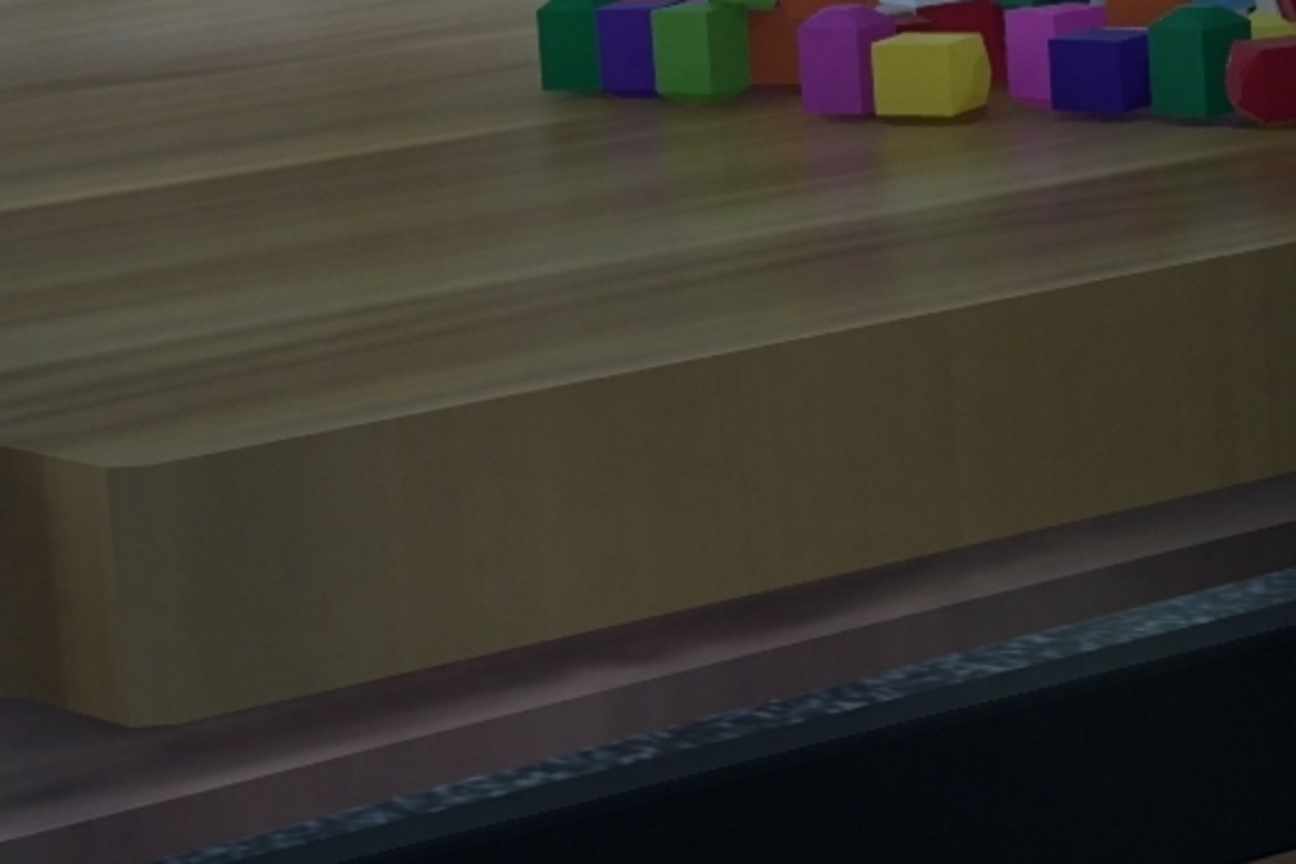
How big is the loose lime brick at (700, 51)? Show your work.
Physical size ≈ 1.2 cm
Endpoints: (698, 2), (704, 101)
Size in the image = sqrt((704 - 698)^2 + (101 - 2)^2) = 99 px
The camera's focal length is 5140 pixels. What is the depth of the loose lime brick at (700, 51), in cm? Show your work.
Depth = focal length * physical size / size in the image = 5140 * 1.2 / 99 = 62.3 cm
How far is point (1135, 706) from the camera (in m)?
0.437
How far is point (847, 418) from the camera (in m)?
0.456
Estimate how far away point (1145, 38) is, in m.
0.564
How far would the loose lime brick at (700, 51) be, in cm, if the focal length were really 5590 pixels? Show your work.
Depth = focal length * physical size / size in the image = 5590 * 1.2 / 99 = 67.8 cm
